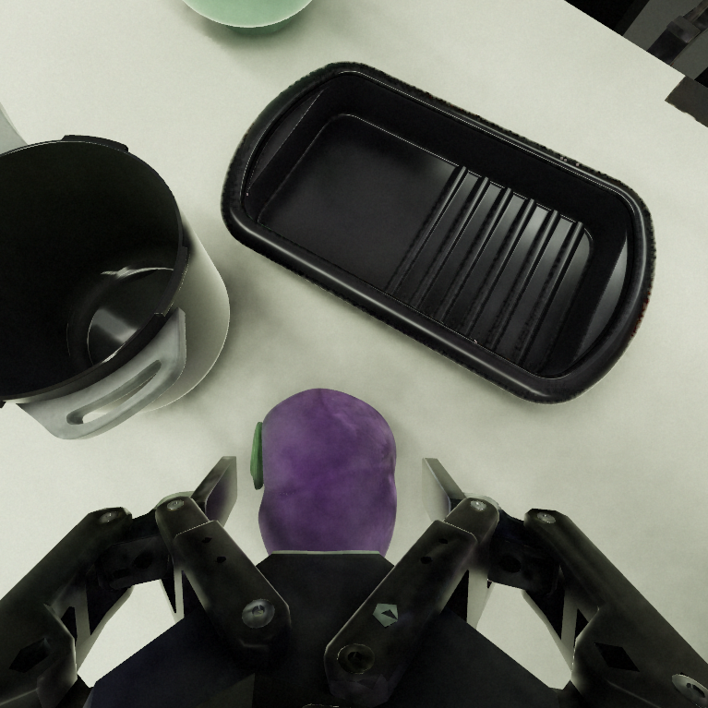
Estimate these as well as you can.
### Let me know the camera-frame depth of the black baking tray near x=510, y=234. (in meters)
0.227 meters.

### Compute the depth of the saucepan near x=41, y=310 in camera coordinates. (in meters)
0.173 meters.

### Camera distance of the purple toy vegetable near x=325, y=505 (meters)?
0.127 meters.

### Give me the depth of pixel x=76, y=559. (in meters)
0.079 meters.

